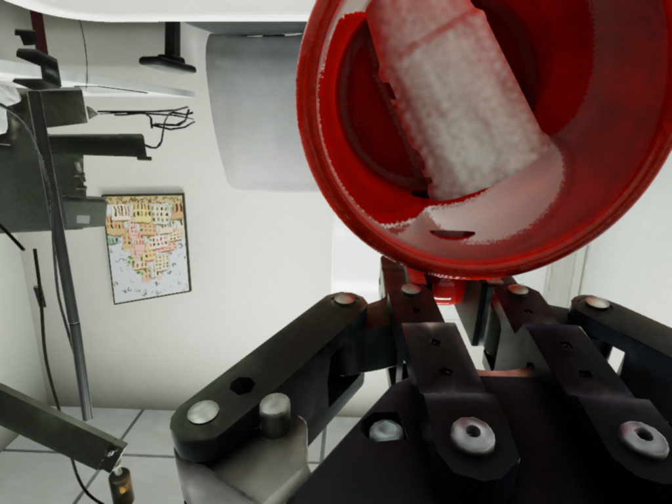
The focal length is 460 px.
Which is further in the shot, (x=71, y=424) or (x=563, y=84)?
(x=71, y=424)

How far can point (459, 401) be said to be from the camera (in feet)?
0.249

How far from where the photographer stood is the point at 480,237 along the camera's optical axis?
0.449 ft

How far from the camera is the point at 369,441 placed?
80 mm

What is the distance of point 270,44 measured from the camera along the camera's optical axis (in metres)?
1.724

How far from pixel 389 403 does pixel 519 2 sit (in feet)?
0.469

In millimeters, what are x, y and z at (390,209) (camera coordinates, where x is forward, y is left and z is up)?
(148, -17, 14)

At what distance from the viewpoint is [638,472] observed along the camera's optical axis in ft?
0.212

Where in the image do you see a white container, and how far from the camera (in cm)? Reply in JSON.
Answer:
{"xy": [465, 130], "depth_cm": 14.4}

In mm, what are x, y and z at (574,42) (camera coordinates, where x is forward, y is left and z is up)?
(141, -73, 64)

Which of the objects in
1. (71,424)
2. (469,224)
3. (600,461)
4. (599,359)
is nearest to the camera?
(600,461)

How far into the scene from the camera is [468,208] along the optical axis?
0.537ft

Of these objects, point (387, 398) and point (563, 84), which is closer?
point (387, 398)

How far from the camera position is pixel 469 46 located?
0.139 m

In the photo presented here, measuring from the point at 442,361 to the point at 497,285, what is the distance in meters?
0.052

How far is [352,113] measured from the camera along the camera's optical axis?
0.601 ft

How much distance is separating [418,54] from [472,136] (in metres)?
0.030

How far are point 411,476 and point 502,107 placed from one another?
0.374 feet
